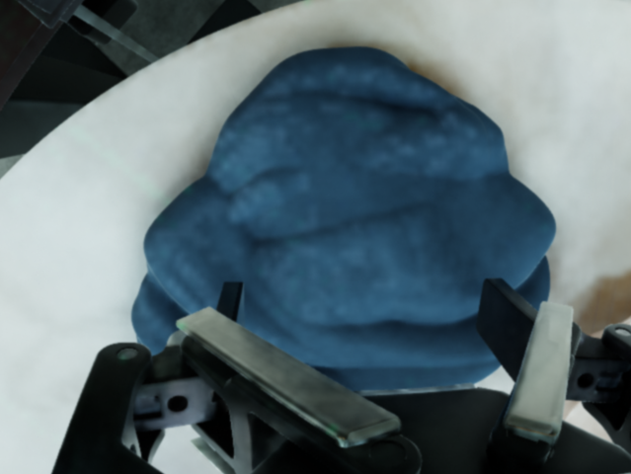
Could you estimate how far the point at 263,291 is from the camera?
0.168m

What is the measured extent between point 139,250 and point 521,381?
15.6 cm

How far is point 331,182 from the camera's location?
0.158m

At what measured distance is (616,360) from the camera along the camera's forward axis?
0.362ft

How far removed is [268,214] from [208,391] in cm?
7.2

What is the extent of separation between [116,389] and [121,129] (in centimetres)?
12.1

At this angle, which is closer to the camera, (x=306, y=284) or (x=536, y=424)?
(x=536, y=424)

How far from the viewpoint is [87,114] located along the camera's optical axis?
0.564 feet

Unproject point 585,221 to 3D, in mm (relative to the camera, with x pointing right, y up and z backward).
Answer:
(132, 7, -201)

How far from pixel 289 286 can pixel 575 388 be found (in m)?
0.103

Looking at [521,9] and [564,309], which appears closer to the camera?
[564,309]

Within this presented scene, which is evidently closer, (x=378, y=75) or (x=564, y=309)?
(x=564, y=309)

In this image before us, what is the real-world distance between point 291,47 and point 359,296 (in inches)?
3.96

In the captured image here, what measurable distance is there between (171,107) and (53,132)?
5.4cm

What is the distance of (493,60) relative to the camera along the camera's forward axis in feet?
0.597

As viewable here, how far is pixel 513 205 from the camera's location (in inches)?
6.66

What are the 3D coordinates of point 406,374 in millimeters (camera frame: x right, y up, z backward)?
(38, -56, -182)

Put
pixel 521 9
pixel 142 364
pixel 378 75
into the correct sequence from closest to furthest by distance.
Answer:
pixel 142 364, pixel 378 75, pixel 521 9

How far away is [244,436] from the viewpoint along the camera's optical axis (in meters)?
0.092

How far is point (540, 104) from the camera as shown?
187 millimetres

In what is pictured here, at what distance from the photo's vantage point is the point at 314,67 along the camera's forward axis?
152 mm

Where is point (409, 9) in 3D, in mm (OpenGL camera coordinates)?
(40, 94, -175)

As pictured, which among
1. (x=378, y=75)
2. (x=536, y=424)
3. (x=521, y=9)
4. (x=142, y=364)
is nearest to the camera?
(x=536, y=424)
